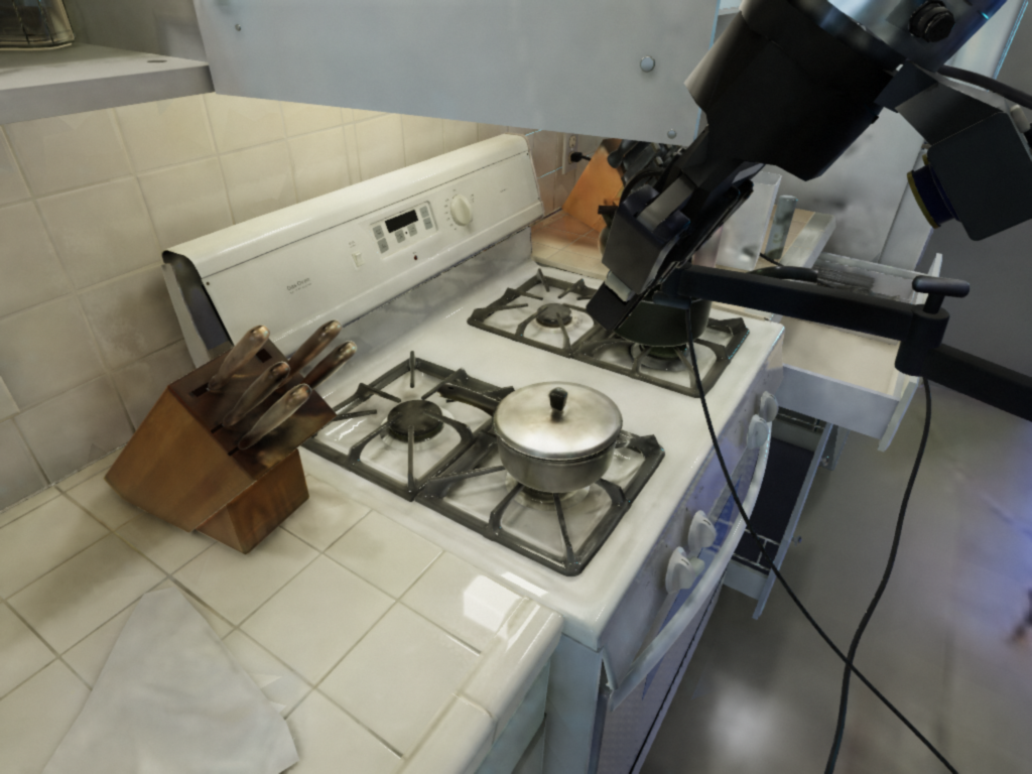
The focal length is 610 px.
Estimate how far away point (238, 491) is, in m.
0.588
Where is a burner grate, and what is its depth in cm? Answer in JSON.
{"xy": [520, 545], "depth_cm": 69.6}
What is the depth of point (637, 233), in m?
0.265
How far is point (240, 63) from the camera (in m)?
0.468
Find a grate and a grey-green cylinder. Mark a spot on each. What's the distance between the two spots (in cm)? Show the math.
Grate: pixel (346, 460), depth: about 81.6 cm
Grey-green cylinder: pixel (781, 212), depth: about 132.4 cm
Gap in the image plane: about 93.1 cm
Depth gap = 132.4 - 81.6 = 50.8 cm
Straight-line distance = sqrt(gap in the image plane^2 + depth gap^2) = sqrt(93.1^2 + 50.8^2) = 106.1 cm
